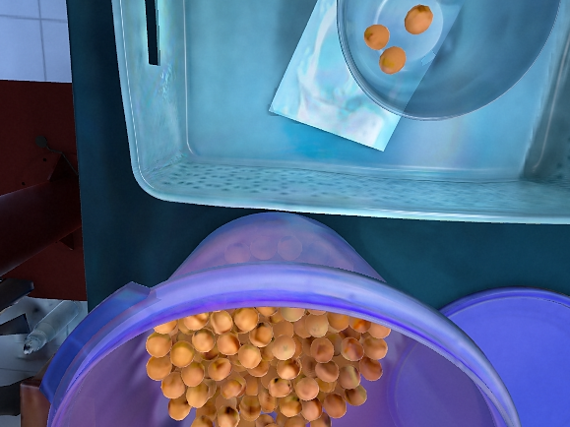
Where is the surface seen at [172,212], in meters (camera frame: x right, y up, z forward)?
(-0.097, 0.001, 0.292)

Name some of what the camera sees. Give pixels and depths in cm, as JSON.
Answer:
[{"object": "orange ball", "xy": [393, 58], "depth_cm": 24.4}]

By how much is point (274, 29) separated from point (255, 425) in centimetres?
30.4

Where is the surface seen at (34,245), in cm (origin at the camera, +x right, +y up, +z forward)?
(-46.7, -6.0, 60.6)

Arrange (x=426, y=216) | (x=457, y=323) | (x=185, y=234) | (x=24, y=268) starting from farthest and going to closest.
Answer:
(x=24, y=268) > (x=457, y=323) > (x=185, y=234) > (x=426, y=216)

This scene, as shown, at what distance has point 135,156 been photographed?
0.206 meters

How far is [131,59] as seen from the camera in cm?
19.1

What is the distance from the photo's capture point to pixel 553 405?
36.1 cm

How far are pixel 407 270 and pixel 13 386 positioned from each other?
3.599ft

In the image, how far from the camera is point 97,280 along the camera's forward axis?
1.003 feet

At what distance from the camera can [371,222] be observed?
30.4 cm

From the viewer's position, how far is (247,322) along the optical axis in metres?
0.232

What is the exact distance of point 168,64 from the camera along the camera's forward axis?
0.782ft

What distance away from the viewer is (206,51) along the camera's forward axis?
258 millimetres

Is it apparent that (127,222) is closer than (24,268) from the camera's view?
Yes

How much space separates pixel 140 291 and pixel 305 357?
0.184m

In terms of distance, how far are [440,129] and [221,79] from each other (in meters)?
0.173

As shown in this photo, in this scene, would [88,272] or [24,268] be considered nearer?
[88,272]
